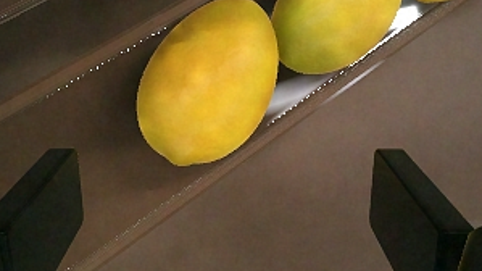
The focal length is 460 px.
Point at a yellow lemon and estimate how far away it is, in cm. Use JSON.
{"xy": [211, 107], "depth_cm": 17.4}
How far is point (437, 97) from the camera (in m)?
0.268
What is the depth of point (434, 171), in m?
0.258
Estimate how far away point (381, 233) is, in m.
0.111
